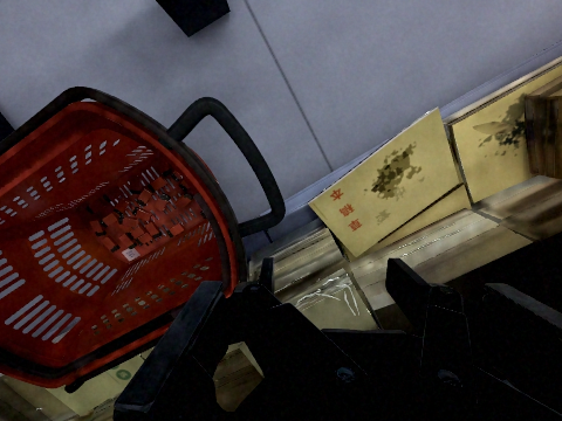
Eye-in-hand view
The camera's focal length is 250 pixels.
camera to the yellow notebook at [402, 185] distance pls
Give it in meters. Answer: 0.488 m
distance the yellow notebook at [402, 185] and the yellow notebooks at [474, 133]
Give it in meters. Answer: 0.145 m
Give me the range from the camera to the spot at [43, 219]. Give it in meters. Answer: 0.514 m
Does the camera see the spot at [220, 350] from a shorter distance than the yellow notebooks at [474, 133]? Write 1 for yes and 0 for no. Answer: 1
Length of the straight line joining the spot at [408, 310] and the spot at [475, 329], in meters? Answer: 0.030 m
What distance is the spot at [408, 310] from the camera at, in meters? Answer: 0.132 m
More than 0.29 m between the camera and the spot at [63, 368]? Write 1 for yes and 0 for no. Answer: 1
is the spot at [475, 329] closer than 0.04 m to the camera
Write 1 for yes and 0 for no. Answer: 0
